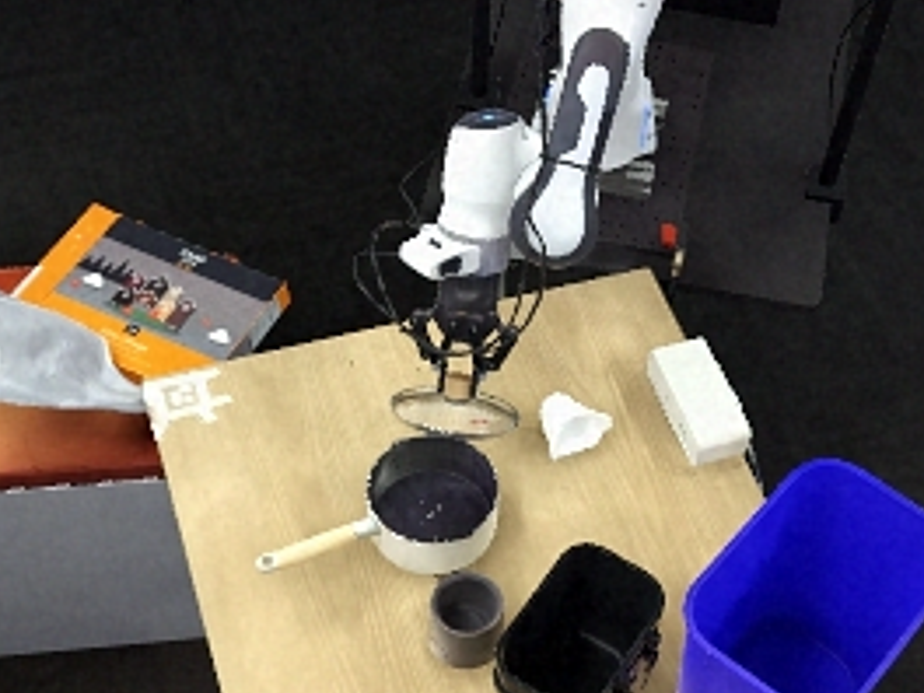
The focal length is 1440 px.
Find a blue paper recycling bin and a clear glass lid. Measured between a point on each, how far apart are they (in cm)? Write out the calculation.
Blue paper recycling bin: pixel (817, 624), depth ≈ 176.1 cm
Clear glass lid: pixel (425, 404), depth ≈ 181.3 cm
Difference across the image ≈ 55.6 cm
Depth difference = 181.3 − 176.1 = 5.2 cm
Distance = √(difference across the image² + depth difference²) = √(55.6² + 5.2²) = 55.8 cm
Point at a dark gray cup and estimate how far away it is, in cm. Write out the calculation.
Location: (463, 610)
Edge pixels: (465, 571), (465, 668)
Apparent size = 668 − 571 = 97 px
Real size ≈ 11.5 cm
Depth = focal length × real size / apparent size = 1440 × 11.5 / 97 = 170.7 cm
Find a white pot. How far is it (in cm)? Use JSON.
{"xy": [418, 516], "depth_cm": 183.3}
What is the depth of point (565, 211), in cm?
156.9
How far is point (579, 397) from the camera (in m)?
1.96
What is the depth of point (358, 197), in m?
3.14
